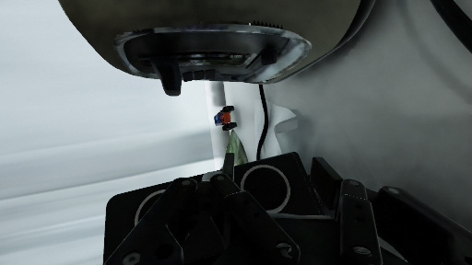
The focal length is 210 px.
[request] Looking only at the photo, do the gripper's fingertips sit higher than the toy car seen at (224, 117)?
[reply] No.
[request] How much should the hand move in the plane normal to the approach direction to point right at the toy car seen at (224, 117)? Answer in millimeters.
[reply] The gripper should go 57 millimeters to the left and 32 millimeters down.
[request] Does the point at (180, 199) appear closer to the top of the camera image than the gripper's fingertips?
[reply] No.
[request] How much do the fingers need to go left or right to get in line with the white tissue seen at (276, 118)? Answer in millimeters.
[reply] Approximately 26 millimeters to the right.
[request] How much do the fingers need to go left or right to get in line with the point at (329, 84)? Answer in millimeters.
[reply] Approximately 55 millimeters to the right.
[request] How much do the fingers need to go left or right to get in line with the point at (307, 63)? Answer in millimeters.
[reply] Approximately 30 millimeters to the right.
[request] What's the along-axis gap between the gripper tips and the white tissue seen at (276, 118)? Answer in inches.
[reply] Close to 4.9 inches.
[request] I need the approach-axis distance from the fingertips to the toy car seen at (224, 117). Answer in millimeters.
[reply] Still 308 millimeters.
